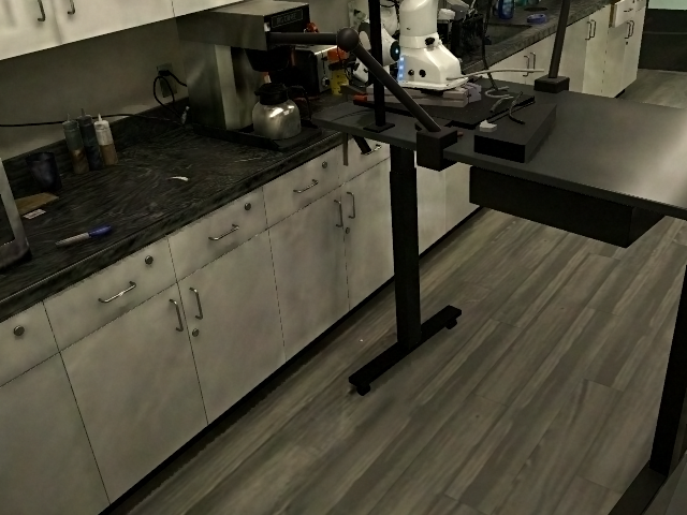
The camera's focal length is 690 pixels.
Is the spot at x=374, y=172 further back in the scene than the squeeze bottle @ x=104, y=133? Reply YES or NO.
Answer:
YES.
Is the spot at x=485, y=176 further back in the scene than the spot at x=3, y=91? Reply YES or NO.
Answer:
NO.
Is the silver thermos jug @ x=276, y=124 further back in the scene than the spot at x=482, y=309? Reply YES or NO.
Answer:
NO.
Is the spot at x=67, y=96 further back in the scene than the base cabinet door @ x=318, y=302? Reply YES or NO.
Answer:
NO.
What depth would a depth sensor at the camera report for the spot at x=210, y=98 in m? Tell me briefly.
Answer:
It's about 2.43 meters away.
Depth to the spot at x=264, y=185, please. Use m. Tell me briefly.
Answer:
Its depth is about 2.25 meters.
